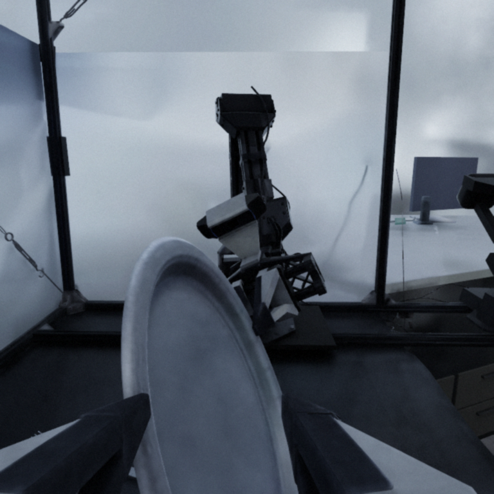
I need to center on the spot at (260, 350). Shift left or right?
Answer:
From what I can see, right.
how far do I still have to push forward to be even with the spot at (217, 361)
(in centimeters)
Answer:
I'd say 15.1 centimeters.
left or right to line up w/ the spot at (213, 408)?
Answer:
Hmm, left.
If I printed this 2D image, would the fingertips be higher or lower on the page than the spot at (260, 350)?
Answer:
The fingertips are lower in the 2D image.
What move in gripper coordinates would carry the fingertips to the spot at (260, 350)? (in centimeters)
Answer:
It's 2.5 centimeters to the right, 9.6 centimeters down and 22.0 centimeters forward.
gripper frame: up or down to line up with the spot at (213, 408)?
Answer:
Shift down.
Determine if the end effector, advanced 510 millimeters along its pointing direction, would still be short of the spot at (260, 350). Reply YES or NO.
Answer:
NO
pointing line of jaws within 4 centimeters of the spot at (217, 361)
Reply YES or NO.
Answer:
NO
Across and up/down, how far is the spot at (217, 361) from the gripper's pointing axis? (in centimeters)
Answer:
The sideways and vertical offset from the gripper's axis to the spot at (217, 361) is 1.1 centimeters to the left and 6.9 centimeters down.
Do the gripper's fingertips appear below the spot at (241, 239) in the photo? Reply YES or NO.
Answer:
YES.
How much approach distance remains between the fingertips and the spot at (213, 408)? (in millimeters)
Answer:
106 millimeters ahead.
